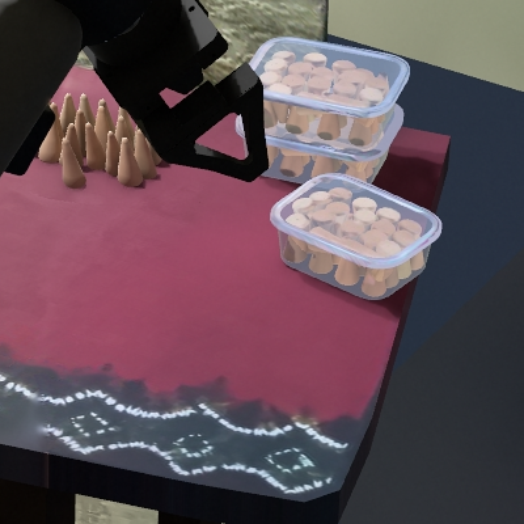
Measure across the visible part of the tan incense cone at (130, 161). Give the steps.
Real size: about 3.2 cm
Edges: (130, 145), (130, 187)
Size in the image = 187 - 145 = 42 px
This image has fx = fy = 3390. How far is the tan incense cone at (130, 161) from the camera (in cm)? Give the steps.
Distance from the camera = focal length * real size / size in the image = 3390 * 3.2 / 42 = 258.3 cm
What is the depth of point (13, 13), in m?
1.665
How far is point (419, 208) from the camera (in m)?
2.497
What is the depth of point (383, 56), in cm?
258.9
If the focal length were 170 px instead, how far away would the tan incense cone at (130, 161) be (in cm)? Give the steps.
Distance from the camera = focal length * real size / size in the image = 170 * 3.2 / 42 = 13.0 cm
